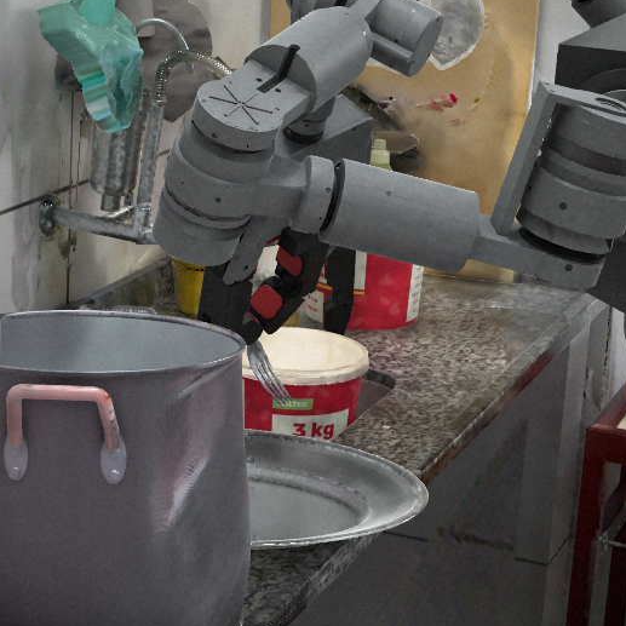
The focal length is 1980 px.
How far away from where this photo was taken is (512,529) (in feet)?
9.643

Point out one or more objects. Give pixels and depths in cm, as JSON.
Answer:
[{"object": "large aluminium pot", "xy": [78, 511], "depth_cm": 153.6}, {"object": "silver fork", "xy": [258, 354], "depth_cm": 217.3}, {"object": "red rack", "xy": [615, 431], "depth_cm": 264.0}, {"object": "silver metal tray", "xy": [373, 499], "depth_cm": 196.9}, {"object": "chrome tap", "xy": [114, 161], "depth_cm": 237.1}]

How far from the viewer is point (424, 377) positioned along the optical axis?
247.5 cm

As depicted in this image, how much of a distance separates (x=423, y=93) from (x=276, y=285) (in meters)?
0.839

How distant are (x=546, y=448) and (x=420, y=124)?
1.678 feet

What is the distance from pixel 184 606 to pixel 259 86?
0.435 metres

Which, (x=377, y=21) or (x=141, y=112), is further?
(x=141, y=112)

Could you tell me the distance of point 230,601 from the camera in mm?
1632

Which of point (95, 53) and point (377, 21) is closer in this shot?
point (377, 21)

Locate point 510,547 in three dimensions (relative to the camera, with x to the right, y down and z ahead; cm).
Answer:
(29.4, 35.0, 294.8)

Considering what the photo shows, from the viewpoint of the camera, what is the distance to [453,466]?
2.950 m

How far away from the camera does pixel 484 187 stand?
291.5cm

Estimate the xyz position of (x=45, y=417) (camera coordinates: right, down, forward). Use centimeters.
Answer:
(-20.7, 8.1, 152.8)

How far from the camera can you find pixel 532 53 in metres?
2.857

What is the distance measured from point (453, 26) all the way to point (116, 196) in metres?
0.474

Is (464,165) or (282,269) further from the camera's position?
(464,165)

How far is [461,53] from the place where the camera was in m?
2.478

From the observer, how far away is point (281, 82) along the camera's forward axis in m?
1.675
